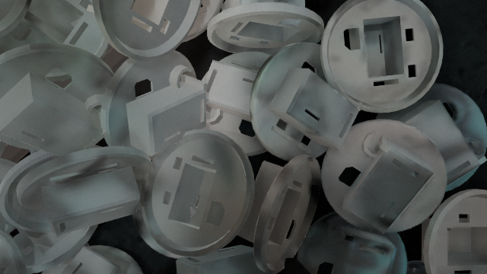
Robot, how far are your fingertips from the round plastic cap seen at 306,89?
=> 5.7 cm.
